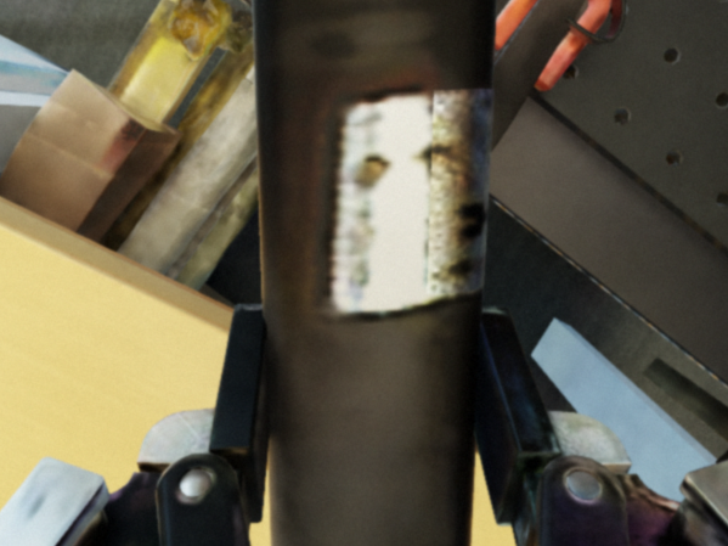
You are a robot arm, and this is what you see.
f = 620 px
Can you tell how far the surface at (x=315, y=362) is from the camera?
(A) 55 mm (B) 120 mm
Answer: (B) 120 mm
How far is the surface at (x=208, y=483) from the surface at (x=315, y=362)?
(A) 111 mm (B) 52 mm (C) 76 mm (D) 36 mm
Answer: (D) 36 mm
Which one is closer up, the surface at (x=419, y=5) or the surface at (x=55, y=380)?
(A) the surface at (x=419, y=5) (B) the surface at (x=55, y=380)
Answer: (A) the surface at (x=419, y=5)
